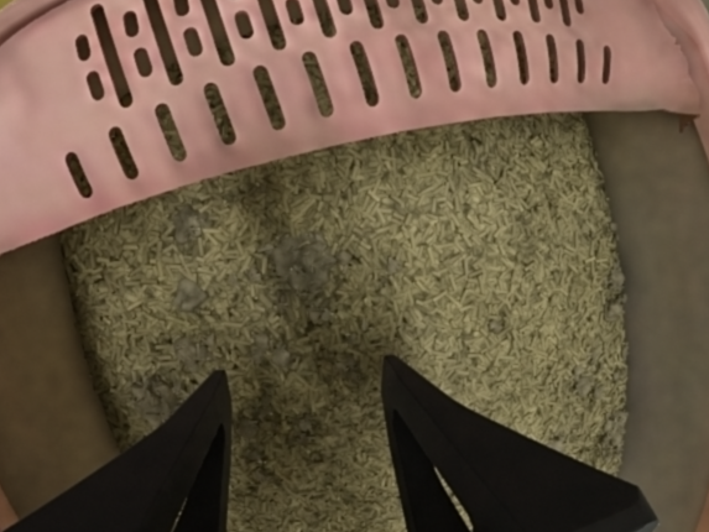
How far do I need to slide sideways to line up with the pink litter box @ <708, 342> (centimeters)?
I'd say 19.9 cm right.
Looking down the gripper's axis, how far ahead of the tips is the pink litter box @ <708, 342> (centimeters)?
Roughly 1.1 cm ahead of the tips.
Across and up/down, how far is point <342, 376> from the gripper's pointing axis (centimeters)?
To line the gripper up with point <342, 376> in its own frame, it should move 1.8 cm right and 5.2 cm down.
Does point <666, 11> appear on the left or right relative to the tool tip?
Looks like right.
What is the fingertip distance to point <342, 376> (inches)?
I'd put it at 3.1 in.
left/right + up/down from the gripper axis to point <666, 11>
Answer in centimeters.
Move the gripper 13.1 cm right and 11.2 cm up.
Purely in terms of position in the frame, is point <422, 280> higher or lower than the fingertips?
Point <422, 280> is higher in the frame.
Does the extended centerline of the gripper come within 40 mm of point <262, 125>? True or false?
False
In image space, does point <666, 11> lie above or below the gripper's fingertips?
In the picture, point <666, 11> is above the gripper's fingertips.
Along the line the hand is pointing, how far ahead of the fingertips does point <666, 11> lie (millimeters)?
32 mm or so.
